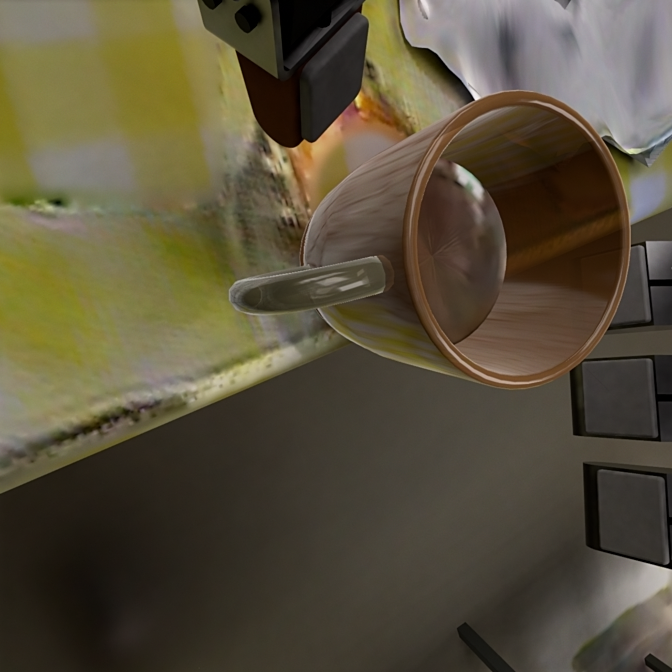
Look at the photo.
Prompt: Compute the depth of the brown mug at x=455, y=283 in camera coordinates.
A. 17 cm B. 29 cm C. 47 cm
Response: A.

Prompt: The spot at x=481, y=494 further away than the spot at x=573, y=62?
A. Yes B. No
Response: A.

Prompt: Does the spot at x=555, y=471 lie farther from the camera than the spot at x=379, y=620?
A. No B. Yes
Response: B.

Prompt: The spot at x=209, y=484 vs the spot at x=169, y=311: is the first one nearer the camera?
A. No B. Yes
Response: A.

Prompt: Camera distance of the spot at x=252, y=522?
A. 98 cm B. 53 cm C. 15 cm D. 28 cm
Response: A.

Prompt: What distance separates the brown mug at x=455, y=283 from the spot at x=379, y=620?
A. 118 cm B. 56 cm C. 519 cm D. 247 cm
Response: A.

